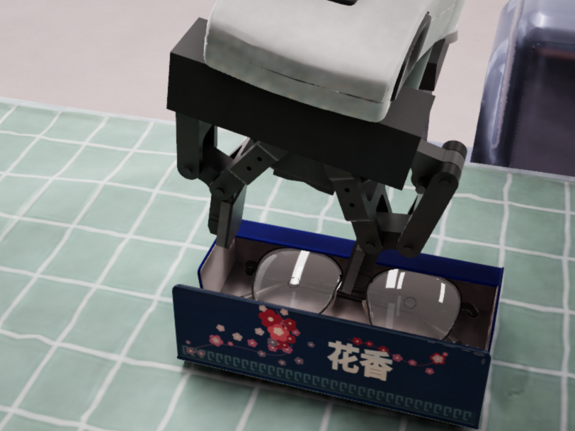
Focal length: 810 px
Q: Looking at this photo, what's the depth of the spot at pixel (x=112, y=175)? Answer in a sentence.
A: Looking through the camera, the spot at pixel (x=112, y=175) is about 0.579 m away.
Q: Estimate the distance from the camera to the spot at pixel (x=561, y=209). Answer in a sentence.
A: The range from the camera to the spot at pixel (x=561, y=209) is 0.542 m.
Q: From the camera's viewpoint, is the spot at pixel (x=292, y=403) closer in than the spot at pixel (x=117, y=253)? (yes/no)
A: yes
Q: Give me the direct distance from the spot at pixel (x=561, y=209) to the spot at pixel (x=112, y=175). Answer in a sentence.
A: The distance separating the spot at pixel (x=561, y=209) and the spot at pixel (x=112, y=175) is roughly 0.312 m.
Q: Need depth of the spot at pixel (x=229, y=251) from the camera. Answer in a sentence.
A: Relative to the camera, the spot at pixel (x=229, y=251) sits at a depth of 0.490 m.
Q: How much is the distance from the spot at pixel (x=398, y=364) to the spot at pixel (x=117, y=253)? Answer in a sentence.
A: The spot at pixel (x=398, y=364) and the spot at pixel (x=117, y=253) sit about 0.210 m from each other.
